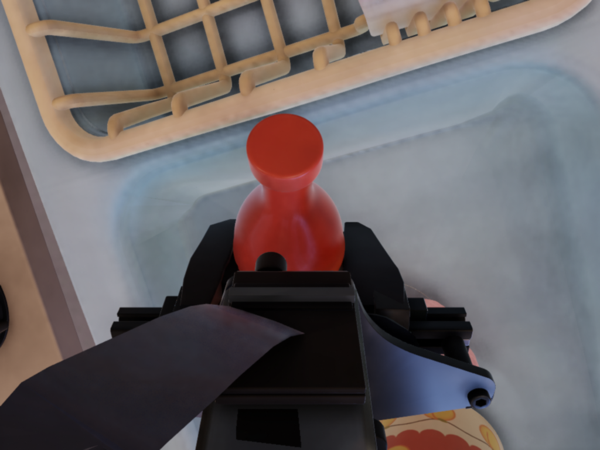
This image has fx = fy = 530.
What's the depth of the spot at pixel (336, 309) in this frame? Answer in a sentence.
Its depth is about 99 mm.

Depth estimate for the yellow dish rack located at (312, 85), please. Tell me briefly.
Estimated at 163 mm.

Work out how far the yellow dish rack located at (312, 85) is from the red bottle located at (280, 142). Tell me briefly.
Estimated: 56 mm.

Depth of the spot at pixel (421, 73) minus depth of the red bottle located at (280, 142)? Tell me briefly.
Roughly 49 mm.

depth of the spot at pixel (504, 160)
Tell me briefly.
Roughly 215 mm from the viewpoint.

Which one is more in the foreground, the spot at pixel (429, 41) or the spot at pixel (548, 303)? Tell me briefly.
The spot at pixel (429, 41), I think.

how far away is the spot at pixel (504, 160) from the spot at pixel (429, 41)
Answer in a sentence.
They're about 81 mm apart.

